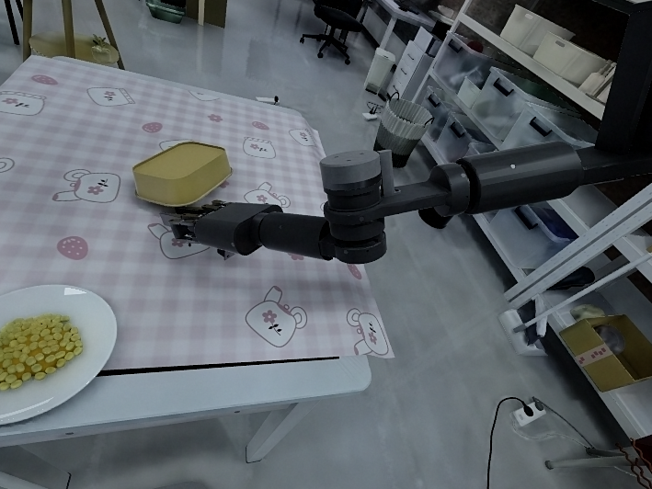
Q: Range to the white round plate @ <51, 301>?
A: 394 mm
Q: I want to know how far the white round plate @ <51, 301> is from the yellow rectangular container @ <194, 165>.
A: 276 mm
Q: Between the yellow rectangular container @ <194, 165> and the surface at <580, 357>, which is nearer the lens?
A: the yellow rectangular container @ <194, 165>
Q: Roughly how much farther back than the surface at <582, 149> is the open carton @ <609, 369>?
A: 1057 mm
Q: Which is the more faraway one, the surface at <80, 380> or the surface at <416, 196>?
A: the surface at <80, 380>
